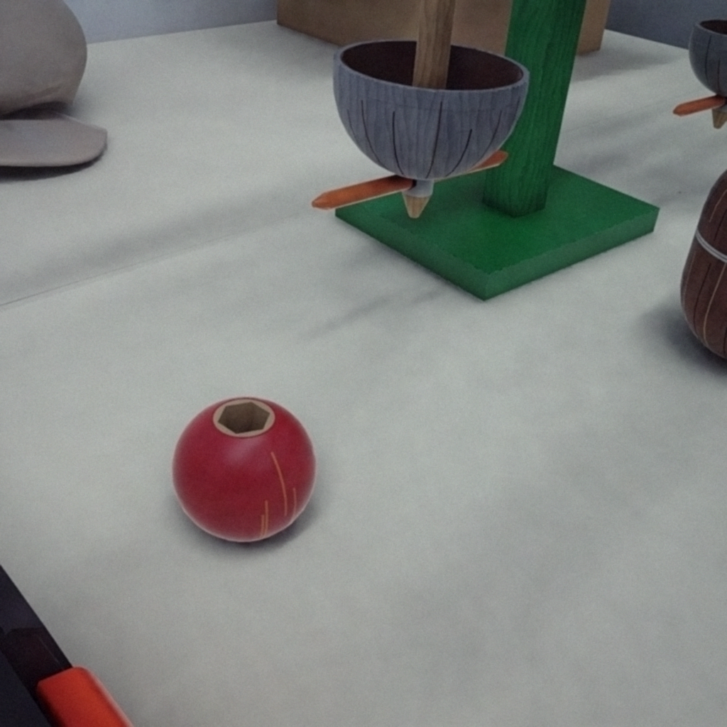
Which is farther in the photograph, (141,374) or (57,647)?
(141,374)

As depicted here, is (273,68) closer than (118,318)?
No

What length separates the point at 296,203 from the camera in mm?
502

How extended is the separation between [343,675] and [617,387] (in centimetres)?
19.0

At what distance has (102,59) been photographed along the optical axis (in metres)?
0.731

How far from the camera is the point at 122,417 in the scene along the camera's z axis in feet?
1.060

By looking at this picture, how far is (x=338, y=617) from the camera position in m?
0.251

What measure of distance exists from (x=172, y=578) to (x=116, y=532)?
0.028 meters

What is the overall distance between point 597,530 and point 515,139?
0.780ft

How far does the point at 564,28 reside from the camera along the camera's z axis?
41.4 centimetres

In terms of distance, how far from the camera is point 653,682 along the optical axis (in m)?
0.239

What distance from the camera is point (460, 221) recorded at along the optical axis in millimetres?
456

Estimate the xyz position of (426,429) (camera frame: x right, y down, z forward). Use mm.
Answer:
(25, 26, 329)

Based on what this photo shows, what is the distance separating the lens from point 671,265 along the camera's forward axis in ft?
1.526

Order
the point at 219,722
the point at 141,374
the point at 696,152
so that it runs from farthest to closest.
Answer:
1. the point at 696,152
2. the point at 141,374
3. the point at 219,722

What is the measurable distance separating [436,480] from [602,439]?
0.074 metres

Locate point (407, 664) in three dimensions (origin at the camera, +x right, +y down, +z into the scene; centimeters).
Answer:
(1.3, 8.7, 23.9)
